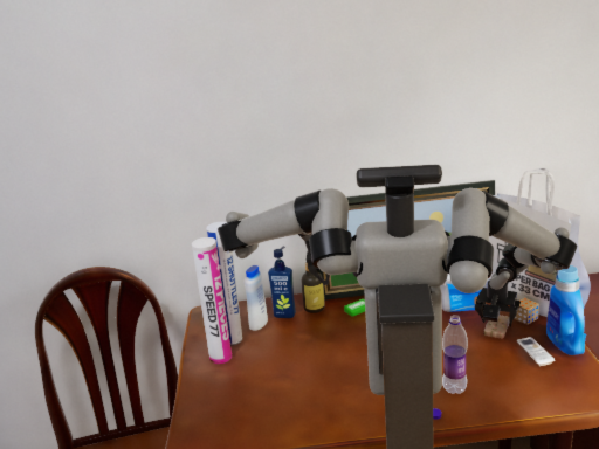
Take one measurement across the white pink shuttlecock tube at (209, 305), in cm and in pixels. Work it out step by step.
True size ≈ 6.6 cm
Opposite edges: (201, 307), (224, 303)
Size in pixels = sqrt((224 - 201)^2 + (307 - 303)^2) = 23 px
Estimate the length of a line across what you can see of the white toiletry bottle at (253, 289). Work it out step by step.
True size ≈ 20.9 cm
Opposite edges: (250, 266), (259, 329)
Size in pixels = sqrt((259 - 250)^2 + (329 - 266)^2) = 64 px
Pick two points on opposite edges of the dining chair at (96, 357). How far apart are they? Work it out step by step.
True size ≈ 42.0 cm
Opposite edges: (38, 357), (174, 357)
Size in pixels = 174 - 38 = 136 px
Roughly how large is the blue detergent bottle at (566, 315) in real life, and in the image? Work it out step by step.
True size ≈ 20.8 cm
Opposite edges: (566, 282), (566, 354)
Size in pixels = 354 - 282 = 72 px
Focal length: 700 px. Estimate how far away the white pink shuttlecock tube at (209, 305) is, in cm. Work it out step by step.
Distance = focal length * true size / size in pixels = 700 * 6.6 / 23 = 200.9 cm
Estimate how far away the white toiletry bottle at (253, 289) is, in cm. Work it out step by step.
Distance = focal length * true size / size in pixels = 700 * 20.9 / 64 = 228.6 cm
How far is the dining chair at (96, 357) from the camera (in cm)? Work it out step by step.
Distance = focal length * true size / size in pixels = 700 * 42.0 / 136 = 216.2 cm
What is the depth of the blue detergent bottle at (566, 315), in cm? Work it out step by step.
Distance = focal length * true size / size in pixels = 700 * 20.8 / 72 = 202.2 cm
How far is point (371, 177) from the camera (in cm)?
147.0
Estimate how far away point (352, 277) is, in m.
2.337
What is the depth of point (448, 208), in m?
2.301
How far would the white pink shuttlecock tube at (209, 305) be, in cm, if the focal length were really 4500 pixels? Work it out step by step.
Distance = focal length * true size / size in pixels = 4500 * 6.6 / 23 = 1291.3 cm
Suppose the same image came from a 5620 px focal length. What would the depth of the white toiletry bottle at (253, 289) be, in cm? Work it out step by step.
Distance = focal length * true size / size in pixels = 5620 * 20.9 / 64 = 1835.3 cm
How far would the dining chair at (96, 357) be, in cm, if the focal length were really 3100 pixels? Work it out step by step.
Distance = focal length * true size / size in pixels = 3100 * 42.0 / 136 = 957.4 cm
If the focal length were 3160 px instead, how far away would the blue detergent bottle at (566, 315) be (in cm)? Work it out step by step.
Distance = focal length * true size / size in pixels = 3160 * 20.8 / 72 = 912.9 cm
